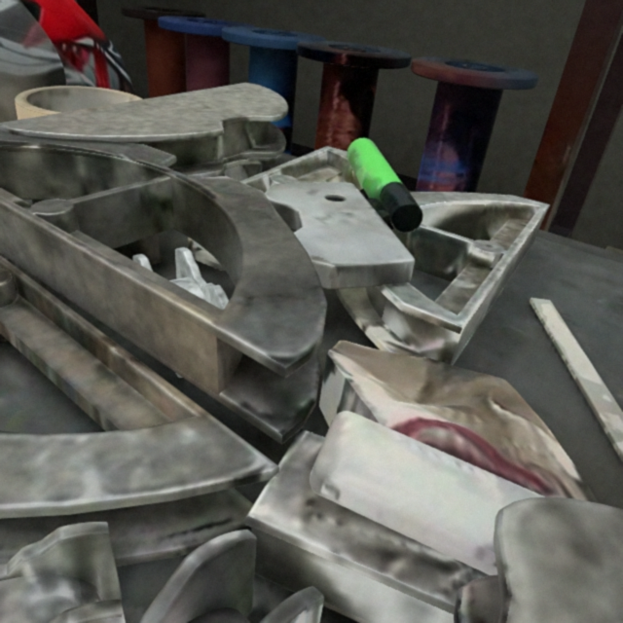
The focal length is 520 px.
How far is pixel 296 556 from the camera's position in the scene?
13.4 cm

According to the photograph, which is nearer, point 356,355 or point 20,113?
point 356,355

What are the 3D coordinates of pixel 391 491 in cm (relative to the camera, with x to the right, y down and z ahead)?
(1.9, 4.2, 12.2)

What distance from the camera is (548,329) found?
0.883 feet

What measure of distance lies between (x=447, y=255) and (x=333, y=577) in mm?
203

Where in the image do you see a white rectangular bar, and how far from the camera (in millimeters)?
(428, 478), 127 millimeters

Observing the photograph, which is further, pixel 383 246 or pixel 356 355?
pixel 383 246

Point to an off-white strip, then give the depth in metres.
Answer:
(569, 345), 0.258 metres

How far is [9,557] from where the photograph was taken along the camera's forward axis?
14.2 centimetres

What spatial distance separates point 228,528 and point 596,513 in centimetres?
10.2

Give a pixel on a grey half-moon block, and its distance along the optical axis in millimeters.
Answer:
[225,130], 348 millimeters

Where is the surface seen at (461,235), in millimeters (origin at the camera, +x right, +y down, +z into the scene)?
(101, -51, 351)

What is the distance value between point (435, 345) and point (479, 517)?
111mm

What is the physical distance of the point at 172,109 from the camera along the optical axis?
356 millimetres

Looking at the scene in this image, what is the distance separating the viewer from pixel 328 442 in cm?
13.0

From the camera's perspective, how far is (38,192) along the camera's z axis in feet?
0.945

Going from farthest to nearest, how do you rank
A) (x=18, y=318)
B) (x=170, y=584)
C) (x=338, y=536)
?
(x=18, y=318), (x=338, y=536), (x=170, y=584)

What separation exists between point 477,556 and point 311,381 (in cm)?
7.4

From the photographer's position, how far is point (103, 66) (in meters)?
0.498

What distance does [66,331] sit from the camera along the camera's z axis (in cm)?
20.2
